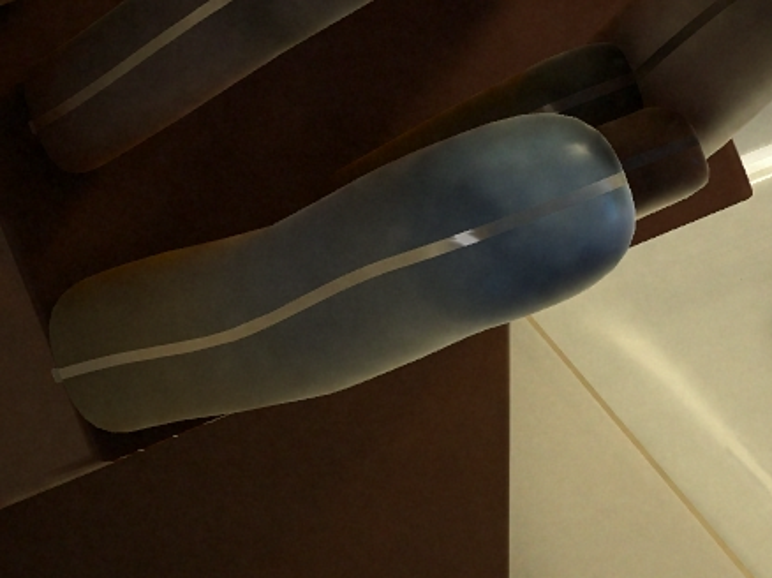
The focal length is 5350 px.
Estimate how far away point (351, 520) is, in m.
0.833
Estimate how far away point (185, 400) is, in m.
0.653
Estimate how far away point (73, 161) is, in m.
0.689
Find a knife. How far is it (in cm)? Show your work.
Position in the image: (117, 342)
Opposite edges: (311, 204), (377, 375)
Span in the image = sqrt((377 - 311)^2 + (375 - 204)^2) = 183 px
True span ≈ 2.1 cm
Depth = focal length * true span / span in the image = 5350 * 2.1 / 183 = 61.4 cm
